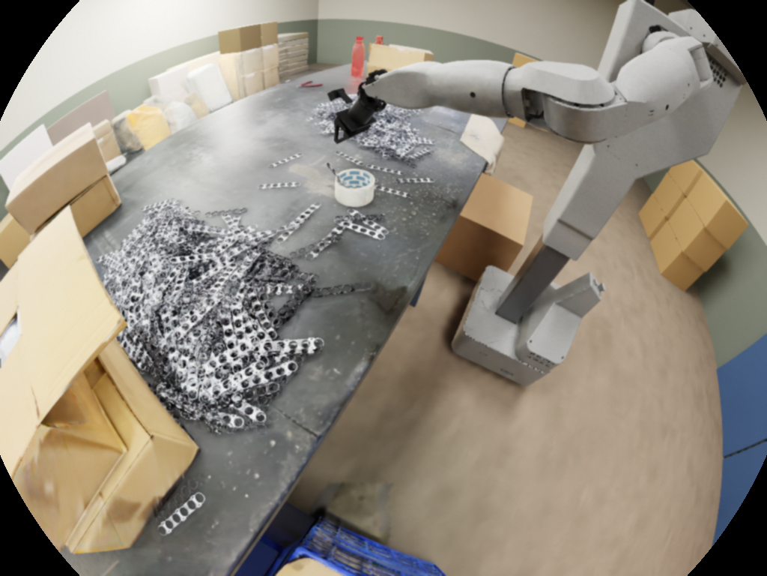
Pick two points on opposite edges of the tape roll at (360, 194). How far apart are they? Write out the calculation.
Physical size ≈ 9.2 cm
Edge pixels: (335, 187), (374, 187)
Apparent size = 374 − 335 = 39 px
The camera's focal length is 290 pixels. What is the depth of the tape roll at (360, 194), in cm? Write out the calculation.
Distance from the camera = focal length × physical size ÷ apparent size = 290 × 9.2 ÷ 39 = 68.4 cm
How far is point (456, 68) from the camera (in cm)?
37.6
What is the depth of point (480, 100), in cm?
37.7
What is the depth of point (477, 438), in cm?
120.2
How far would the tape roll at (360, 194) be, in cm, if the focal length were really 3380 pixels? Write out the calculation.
Distance from the camera = focal length × physical size ÷ apparent size = 3380 × 9.2 ÷ 39 = 797.3 cm
